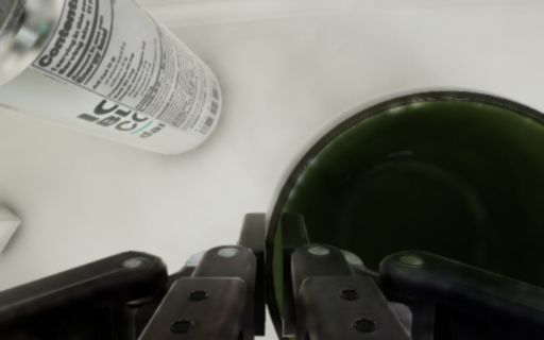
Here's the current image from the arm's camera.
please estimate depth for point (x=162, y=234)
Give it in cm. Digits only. 26
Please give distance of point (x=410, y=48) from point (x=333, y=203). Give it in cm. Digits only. 9
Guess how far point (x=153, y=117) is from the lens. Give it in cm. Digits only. 19
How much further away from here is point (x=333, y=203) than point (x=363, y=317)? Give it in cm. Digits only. 15
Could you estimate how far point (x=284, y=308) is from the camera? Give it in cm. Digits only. 11
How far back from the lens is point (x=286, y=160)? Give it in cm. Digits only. 25
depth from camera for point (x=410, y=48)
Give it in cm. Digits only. 24
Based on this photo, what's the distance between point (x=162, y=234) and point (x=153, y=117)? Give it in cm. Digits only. 9
